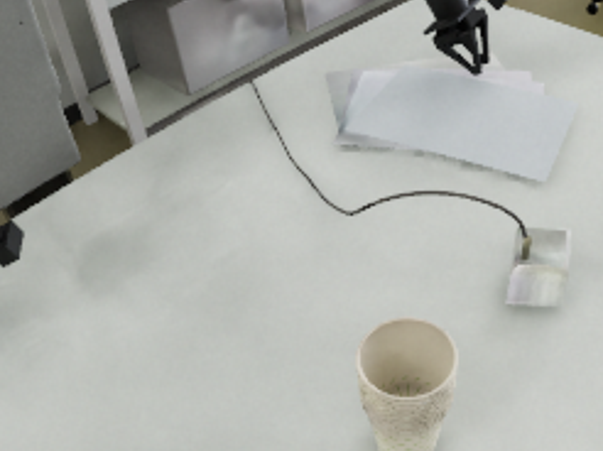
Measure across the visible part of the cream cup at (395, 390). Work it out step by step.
Actual size ≈ 6.8 cm
Opposite edges: (360, 390), (453, 390)
Apparent size = 453 - 360 = 93 px
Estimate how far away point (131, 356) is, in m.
0.637
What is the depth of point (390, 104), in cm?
93.8
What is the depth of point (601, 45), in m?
1.043
